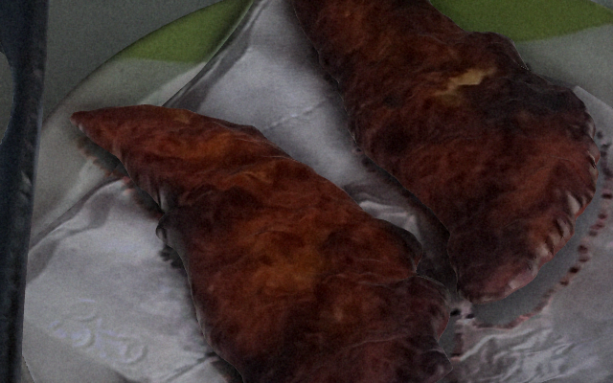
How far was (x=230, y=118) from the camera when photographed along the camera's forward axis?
18.06 inches

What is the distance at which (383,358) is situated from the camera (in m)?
0.37

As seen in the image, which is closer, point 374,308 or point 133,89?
point 374,308

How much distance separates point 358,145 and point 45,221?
0.260 feet

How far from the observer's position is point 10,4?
356 mm

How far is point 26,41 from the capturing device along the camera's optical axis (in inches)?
13.87

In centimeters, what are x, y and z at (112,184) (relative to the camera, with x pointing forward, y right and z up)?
(44.0, -4.8, 0.2)

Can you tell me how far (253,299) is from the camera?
1.295 feet

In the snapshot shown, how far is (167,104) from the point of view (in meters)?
0.46

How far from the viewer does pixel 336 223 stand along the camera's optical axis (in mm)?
412

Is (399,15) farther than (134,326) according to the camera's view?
Yes

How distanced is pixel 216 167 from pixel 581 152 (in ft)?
0.28

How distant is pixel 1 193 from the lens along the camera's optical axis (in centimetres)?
33.4

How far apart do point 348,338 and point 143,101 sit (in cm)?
10.8

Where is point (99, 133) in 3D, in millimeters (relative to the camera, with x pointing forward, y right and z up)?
(441, -51, 14)

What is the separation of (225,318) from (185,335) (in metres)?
0.01
